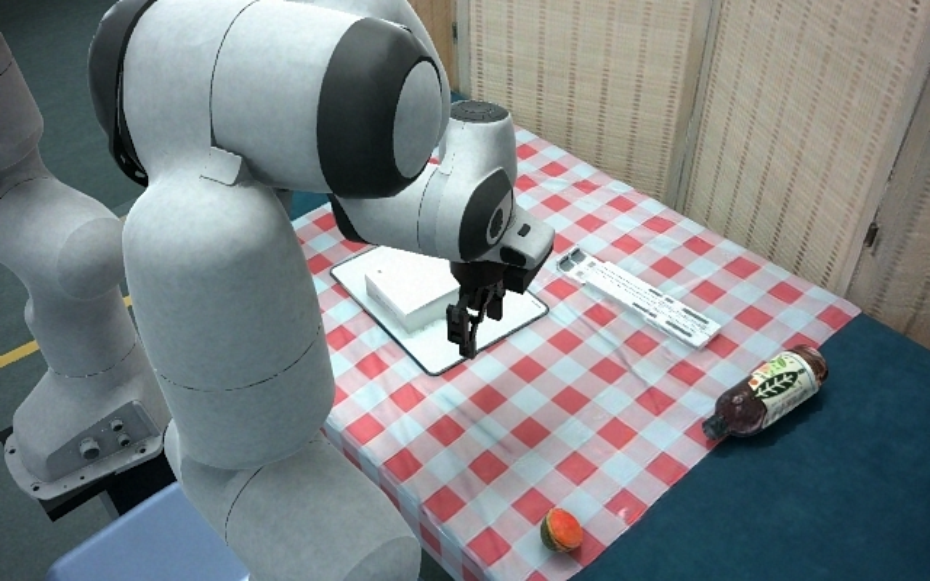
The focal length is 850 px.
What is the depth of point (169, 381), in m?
0.512
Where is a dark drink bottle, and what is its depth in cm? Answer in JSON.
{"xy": [778, 375], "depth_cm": 112.6}
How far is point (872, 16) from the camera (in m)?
1.172
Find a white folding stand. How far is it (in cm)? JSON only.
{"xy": [686, 318], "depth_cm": 128.6}
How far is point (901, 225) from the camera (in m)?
1.256
